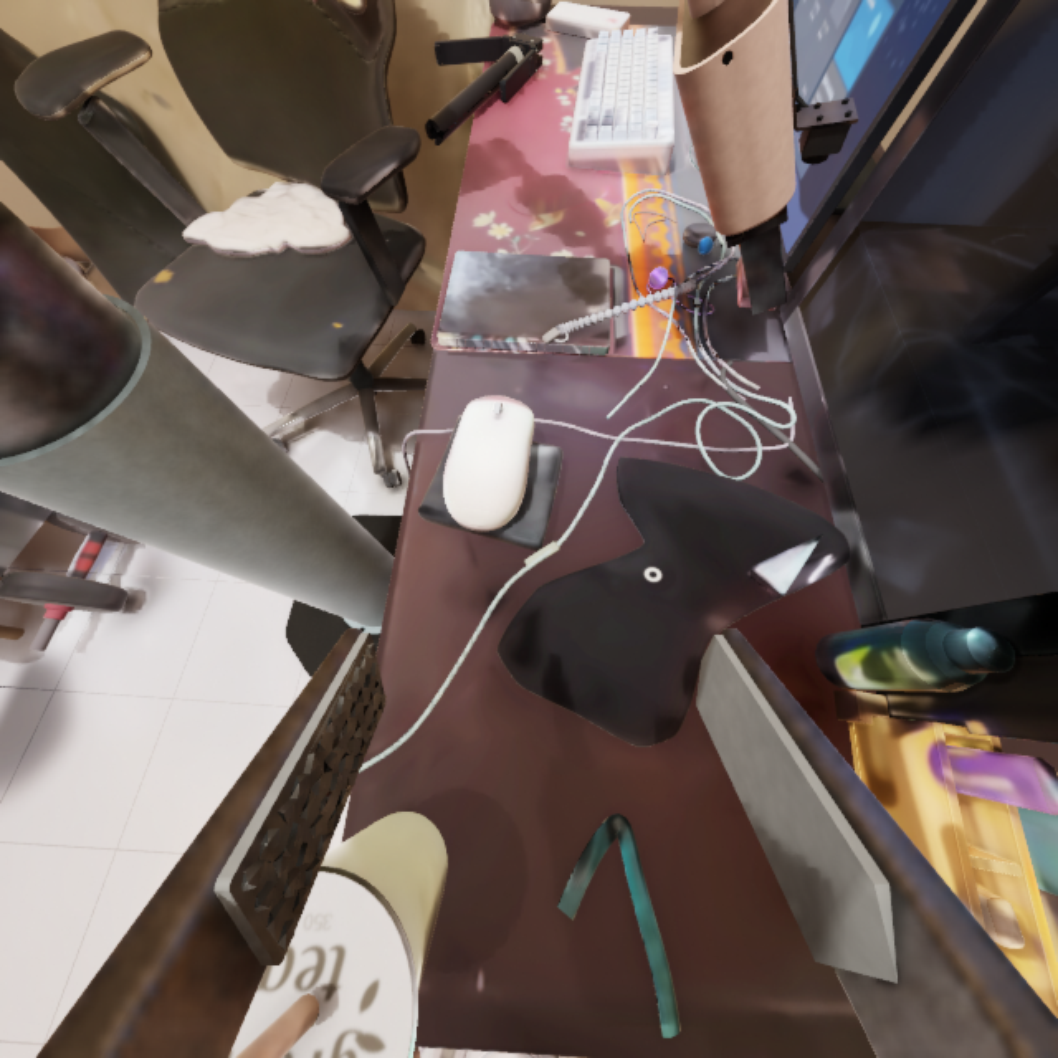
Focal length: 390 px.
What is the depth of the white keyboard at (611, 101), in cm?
53.6
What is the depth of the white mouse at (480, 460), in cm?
28.8
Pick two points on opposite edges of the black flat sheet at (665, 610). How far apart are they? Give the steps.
Real size ≈ 23.0 cm
Endpoints: (591, 722), (750, 484)
Apparent size = √((750 − 591)² + (722 − 484)²) = 286 px
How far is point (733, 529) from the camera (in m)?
0.312
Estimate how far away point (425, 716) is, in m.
0.268
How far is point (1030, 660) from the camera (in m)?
0.190
